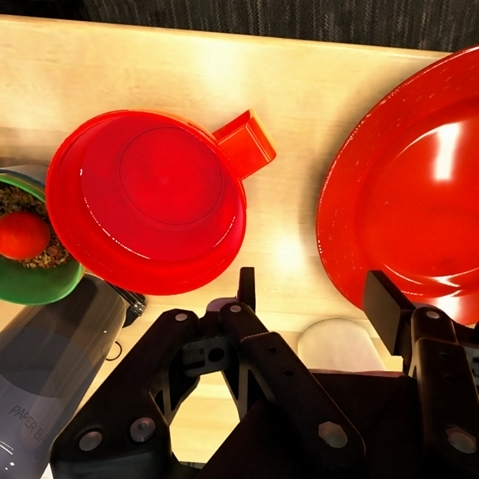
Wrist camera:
> what depth is the red container at (139,219) at
(Unit: cm)
27.7 cm
> Give me the width of the red container at (139,219), please. (Unit: cm)
13.8 cm
